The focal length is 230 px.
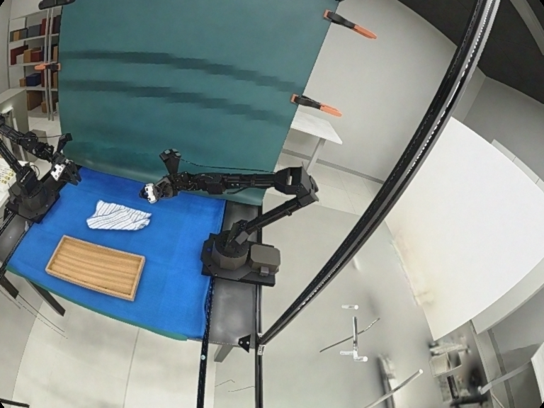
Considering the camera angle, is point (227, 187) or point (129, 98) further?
point (129, 98)

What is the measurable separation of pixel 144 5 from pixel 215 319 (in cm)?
119.2

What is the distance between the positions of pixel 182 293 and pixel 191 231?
28.9 cm

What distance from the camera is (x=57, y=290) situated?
0.508 meters

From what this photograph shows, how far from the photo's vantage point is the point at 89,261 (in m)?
0.636

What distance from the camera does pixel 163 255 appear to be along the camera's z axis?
791mm

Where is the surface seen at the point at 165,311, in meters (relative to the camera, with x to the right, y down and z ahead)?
(-0.344, 0.346, 0.639)

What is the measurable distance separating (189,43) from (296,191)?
70.0 cm

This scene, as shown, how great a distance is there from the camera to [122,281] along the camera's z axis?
0.644 metres

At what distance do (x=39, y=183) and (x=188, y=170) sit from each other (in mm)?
741

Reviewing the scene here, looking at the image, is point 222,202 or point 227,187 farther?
point 222,202

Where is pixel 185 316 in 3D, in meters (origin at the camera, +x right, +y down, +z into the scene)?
(-0.279, 0.364, 0.650)

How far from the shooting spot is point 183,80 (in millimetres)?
792

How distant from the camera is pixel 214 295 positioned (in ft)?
2.456

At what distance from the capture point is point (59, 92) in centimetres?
71.4

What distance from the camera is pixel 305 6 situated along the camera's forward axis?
619mm

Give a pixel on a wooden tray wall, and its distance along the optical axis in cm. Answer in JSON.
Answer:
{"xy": [139, 257], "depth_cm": 72.0}
